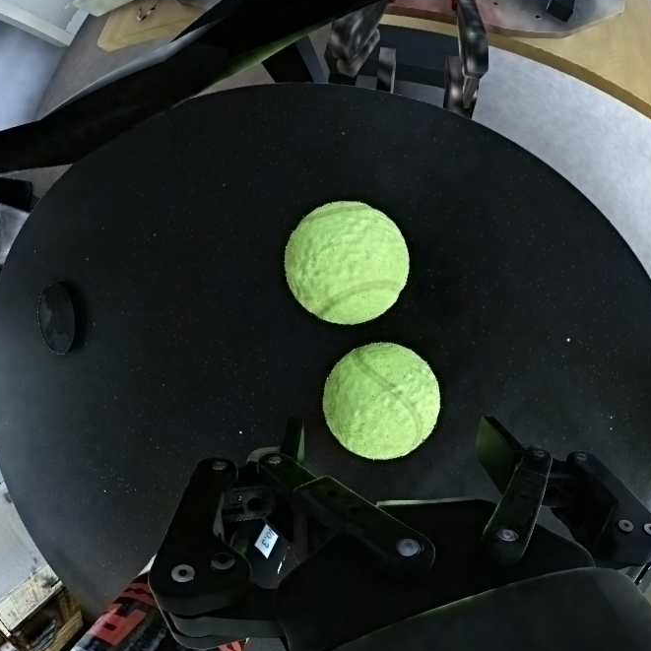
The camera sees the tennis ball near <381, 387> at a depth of 164 mm.
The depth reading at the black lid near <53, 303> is 274 mm.
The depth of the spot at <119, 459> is 293 mm.
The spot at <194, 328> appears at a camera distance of 250 mm.
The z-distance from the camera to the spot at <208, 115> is 224 mm.
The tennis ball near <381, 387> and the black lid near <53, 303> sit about 333 mm from each other.
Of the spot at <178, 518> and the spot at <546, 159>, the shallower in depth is the spot at <178, 518>.
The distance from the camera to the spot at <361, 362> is 176 mm.
